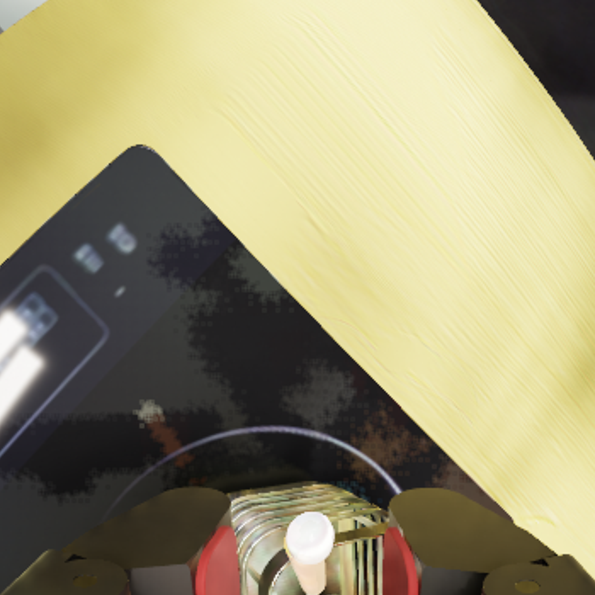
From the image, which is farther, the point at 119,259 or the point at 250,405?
the point at 250,405

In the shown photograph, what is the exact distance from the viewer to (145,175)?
283 millimetres

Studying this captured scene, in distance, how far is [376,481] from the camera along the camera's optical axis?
0.322 metres

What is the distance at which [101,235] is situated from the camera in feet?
0.896

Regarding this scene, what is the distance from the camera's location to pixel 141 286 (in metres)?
0.280

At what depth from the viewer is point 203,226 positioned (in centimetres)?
29.3

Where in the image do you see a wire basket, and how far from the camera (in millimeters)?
[277, 583], 281 millimeters

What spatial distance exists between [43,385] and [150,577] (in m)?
0.149

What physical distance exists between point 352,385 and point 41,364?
164 millimetres

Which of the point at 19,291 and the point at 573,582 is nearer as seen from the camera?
the point at 573,582

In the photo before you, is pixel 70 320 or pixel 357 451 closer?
pixel 70 320

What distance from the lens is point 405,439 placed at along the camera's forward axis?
1.087ft

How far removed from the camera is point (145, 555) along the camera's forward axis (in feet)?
0.466

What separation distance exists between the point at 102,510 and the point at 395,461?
0.164 meters

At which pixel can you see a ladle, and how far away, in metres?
(303, 539), 0.146 metres

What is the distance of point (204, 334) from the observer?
290 millimetres

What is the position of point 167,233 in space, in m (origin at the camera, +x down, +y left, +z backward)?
(-0.031, 0.065, -0.286)

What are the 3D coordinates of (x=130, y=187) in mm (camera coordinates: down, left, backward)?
(-53, 83, -280)

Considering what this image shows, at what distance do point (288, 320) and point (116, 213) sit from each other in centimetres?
10.4
